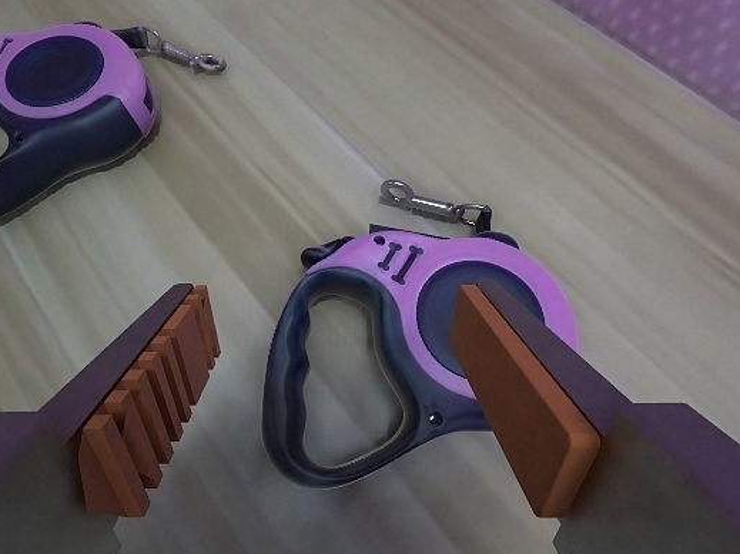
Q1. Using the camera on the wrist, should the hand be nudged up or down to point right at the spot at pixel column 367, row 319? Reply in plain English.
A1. Move down in the image.

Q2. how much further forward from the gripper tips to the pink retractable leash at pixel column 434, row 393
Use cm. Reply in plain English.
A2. The pink retractable leash at pixel column 434, row 393: 3.3 centimetres.

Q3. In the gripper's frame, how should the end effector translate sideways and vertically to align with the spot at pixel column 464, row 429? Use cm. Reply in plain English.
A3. The alignment correction needed for the spot at pixel column 464, row 429 in the gripper's frame is 4.7 centimetres to the right and 6.3 centimetres down.

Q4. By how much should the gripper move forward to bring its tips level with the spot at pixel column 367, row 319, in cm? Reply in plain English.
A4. Still 8.0 centimetres.

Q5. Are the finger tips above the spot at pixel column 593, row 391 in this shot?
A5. Yes.

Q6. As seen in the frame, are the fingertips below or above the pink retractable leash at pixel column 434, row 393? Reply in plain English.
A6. In the frame, the fingertips are above the pink retractable leash at pixel column 434, row 393.

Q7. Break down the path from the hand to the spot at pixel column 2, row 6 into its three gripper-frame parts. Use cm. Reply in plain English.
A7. 22.1 centimetres to the left, 9.8 centimetres up and 24.5 centimetres forward in the hand's frame.

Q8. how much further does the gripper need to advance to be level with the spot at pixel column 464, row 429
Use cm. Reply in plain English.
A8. 2.7 centimetres.

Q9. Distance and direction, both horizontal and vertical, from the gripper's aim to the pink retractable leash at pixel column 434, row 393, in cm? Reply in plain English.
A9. About 3.6 centimetres to the right and 5.1 centimetres down.

